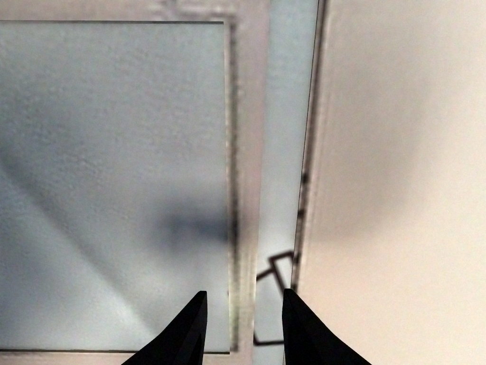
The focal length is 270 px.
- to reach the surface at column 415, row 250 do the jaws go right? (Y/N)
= Y
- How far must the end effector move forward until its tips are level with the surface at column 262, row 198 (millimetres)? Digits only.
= 34
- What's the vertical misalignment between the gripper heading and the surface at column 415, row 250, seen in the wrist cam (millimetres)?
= up 4
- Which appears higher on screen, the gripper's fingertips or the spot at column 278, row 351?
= the gripper's fingertips
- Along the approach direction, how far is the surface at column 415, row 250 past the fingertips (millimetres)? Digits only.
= 32
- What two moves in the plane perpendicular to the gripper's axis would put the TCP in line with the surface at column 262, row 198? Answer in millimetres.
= right 8 and up 30
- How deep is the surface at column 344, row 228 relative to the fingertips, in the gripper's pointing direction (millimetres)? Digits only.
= 32
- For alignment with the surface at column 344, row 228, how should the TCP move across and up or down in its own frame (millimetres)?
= right 48 and up 16
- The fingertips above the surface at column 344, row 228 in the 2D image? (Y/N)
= N
